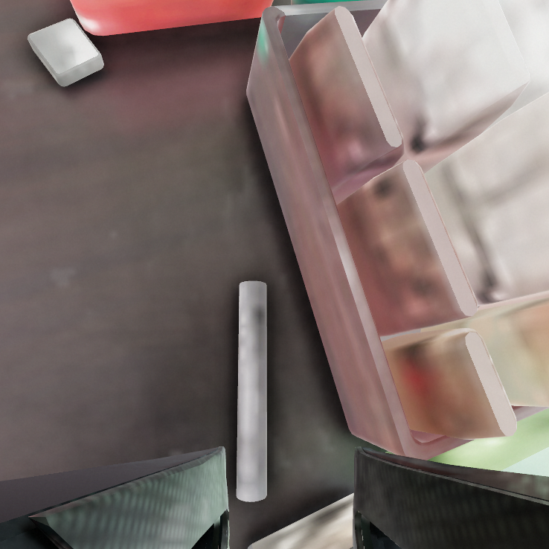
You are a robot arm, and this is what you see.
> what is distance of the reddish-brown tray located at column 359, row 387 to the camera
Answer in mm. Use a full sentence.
The reddish-brown tray located at column 359, row 387 has a depth from the camera of 122 mm.
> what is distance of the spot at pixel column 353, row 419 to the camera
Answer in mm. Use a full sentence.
The spot at pixel column 353, row 419 has a depth from the camera of 133 mm.
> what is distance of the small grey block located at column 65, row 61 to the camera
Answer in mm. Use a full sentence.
The small grey block located at column 65, row 61 has a depth from the camera of 142 mm.
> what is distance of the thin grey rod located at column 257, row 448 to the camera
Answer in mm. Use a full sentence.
The thin grey rod located at column 257, row 448 has a depth from the camera of 124 mm.
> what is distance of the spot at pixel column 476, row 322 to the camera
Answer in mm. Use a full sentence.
The spot at pixel column 476, row 322 has a depth from the camera of 120 mm.
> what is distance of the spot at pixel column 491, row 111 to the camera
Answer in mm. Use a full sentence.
The spot at pixel column 491, row 111 has a depth from the camera of 109 mm.
